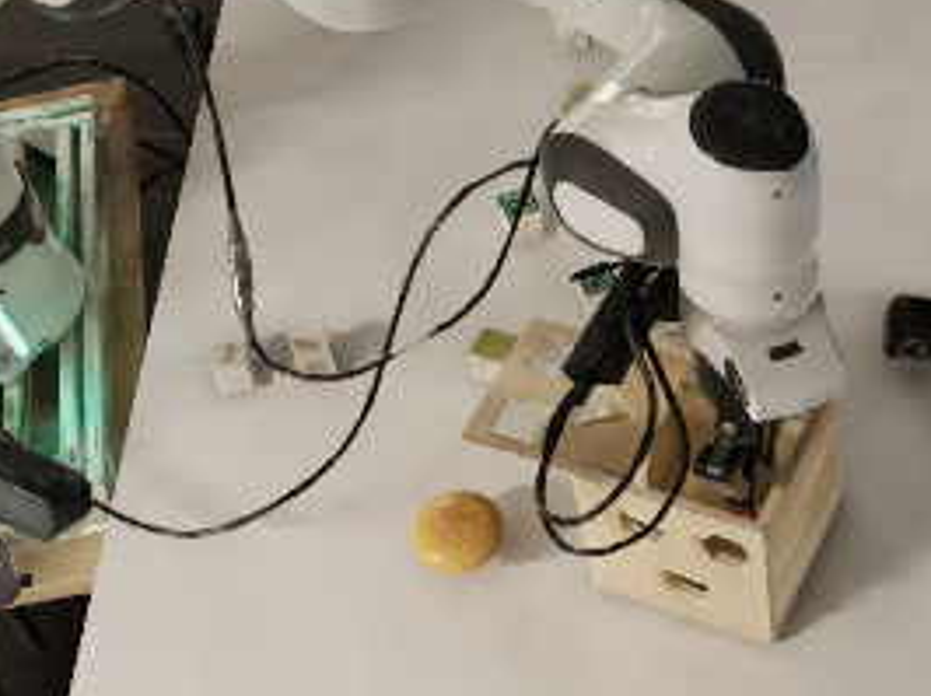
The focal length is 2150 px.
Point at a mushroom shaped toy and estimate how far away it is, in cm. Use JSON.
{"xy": [470, 515], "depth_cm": 160.3}
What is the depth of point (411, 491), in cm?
169.1
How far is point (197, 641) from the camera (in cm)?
164.0
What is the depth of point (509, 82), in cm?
195.0
